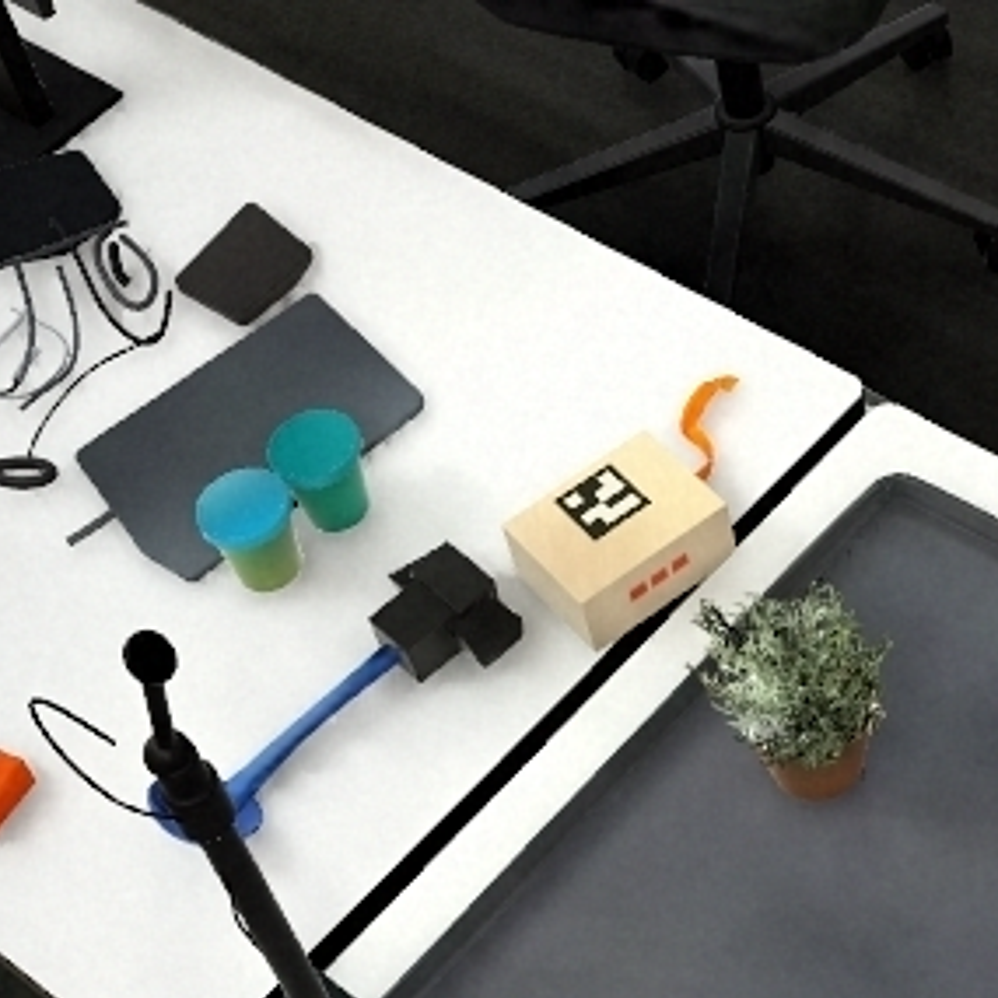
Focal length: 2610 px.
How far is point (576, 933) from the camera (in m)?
1.782
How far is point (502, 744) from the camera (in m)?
1.899
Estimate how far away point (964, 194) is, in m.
3.100
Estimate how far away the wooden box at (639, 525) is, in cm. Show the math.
Physical size ≈ 15.1 cm
Opposite edges: (539, 596), (703, 481)
Size in the image = √((703 - 539)² + (596 - 481)²) = 200 px
Distance from the camera = focal length · physical size / size in the image = 2610 · 15.1 / 200 = 197.1 cm
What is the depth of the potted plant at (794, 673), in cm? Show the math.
Physical size ≈ 10.9 cm
Opposite edges: (738, 730), (854, 614)
Size in the image = √((854 - 738)² + (730 - 614)²) = 164 px
Distance from the camera = focal length · physical size / size in the image = 2610 · 10.9 / 164 = 173.5 cm
